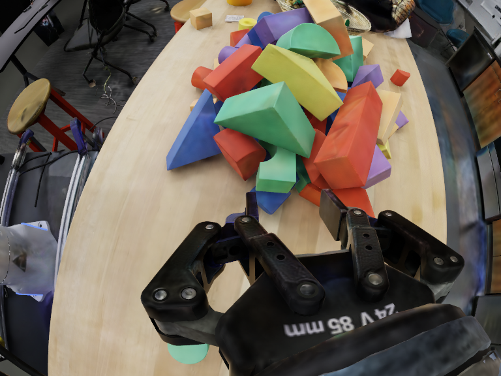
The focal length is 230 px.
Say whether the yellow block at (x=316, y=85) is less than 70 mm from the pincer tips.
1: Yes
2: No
2: No
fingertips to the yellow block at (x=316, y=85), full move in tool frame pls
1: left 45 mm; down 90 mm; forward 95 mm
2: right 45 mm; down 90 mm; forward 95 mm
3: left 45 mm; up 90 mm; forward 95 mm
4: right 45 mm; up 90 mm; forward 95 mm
4: right 45 mm; up 90 mm; forward 95 mm
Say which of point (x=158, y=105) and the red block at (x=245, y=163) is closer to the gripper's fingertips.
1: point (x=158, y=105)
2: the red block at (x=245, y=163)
2: the red block at (x=245, y=163)
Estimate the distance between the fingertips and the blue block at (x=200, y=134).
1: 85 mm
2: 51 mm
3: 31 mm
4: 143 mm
4: 143 mm
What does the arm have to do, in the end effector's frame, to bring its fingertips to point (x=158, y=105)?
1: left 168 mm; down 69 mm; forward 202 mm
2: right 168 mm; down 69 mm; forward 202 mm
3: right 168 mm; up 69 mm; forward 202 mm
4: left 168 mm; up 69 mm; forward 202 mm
4: left 168 mm; up 69 mm; forward 202 mm
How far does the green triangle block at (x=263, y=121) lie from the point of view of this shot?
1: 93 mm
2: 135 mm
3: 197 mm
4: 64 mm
3: 197 mm
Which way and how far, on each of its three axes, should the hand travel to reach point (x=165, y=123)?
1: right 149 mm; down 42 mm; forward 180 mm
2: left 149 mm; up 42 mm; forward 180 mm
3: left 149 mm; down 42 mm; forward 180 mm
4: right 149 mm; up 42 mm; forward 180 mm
2: left 149 mm; up 42 mm; forward 180 mm
